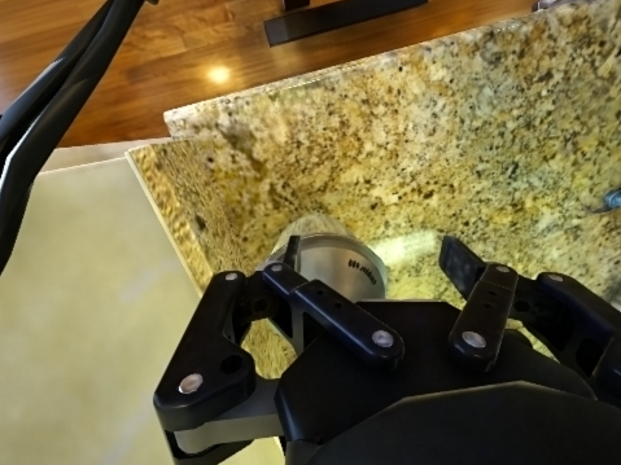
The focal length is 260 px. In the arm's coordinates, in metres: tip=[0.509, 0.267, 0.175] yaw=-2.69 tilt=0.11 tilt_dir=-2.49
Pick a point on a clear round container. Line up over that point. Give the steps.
Clear round container: pixel (311, 220)
Where the gripper would land: (330, 182)
Offset right in the picture ≈ -0.028 m
Offset up in the picture ≈ -0.037 m
Picture right, in the arm's axes = (cos(yaw), sin(yaw)) = (cos(-2.69), sin(-2.69)) = (-0.900, -0.436)
Picture up, in the arm's axes = (-sin(yaw), cos(yaw)) = (0.436, -0.900)
Move = offset right · picture right + offset up · picture up = -0.028 · (-0.900, -0.436) + (-0.037) · (0.436, -0.900) = (0.009, 0.046) m
Goal = tip + move = (0.509, 0.267) + (0.009, 0.046) = (0.518, 0.313) m
Length of the move = √(0.009² + 0.046²) = 0.047 m
Lined up to begin with (within 0.02 m)? 0.047 ≥ 0.02, so no
